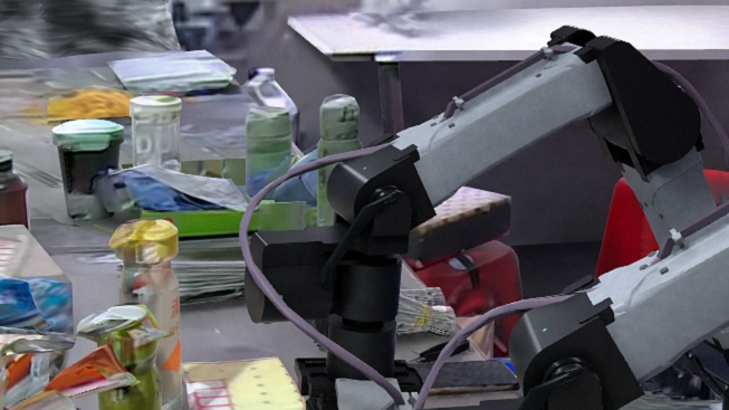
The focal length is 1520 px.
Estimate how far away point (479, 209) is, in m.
2.75
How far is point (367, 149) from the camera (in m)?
1.25
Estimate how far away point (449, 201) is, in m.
2.79
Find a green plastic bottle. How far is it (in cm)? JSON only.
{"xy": [120, 361], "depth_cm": 141.9}
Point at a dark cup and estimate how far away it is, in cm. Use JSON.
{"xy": [96, 161], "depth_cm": 222.7}
